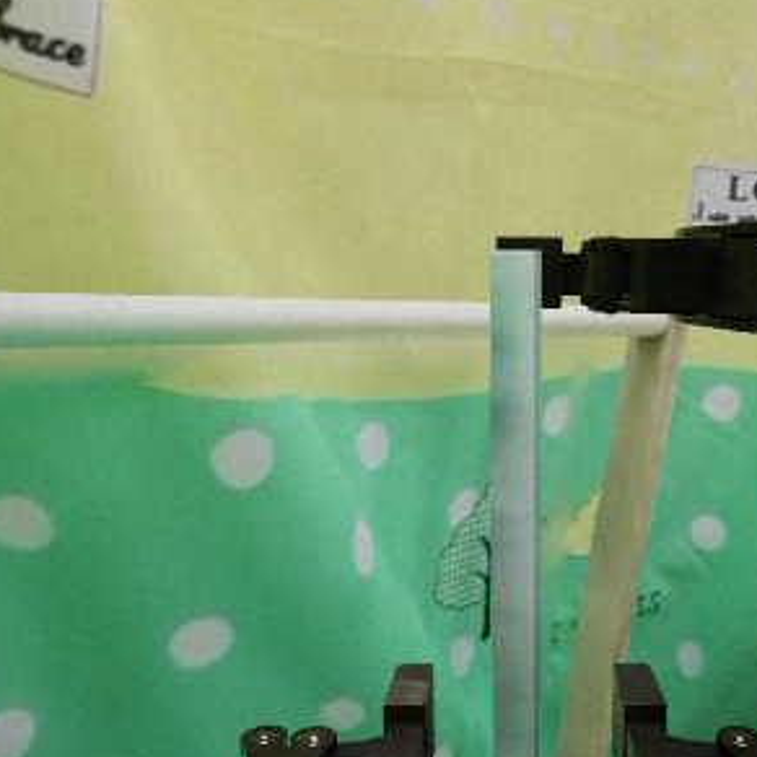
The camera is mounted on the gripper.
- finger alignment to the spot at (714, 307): right by 4 cm, up by 8 cm
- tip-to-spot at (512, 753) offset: left by 0 cm, down by 2 cm, forward by 3 cm
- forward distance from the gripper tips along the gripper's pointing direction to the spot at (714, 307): 4 cm
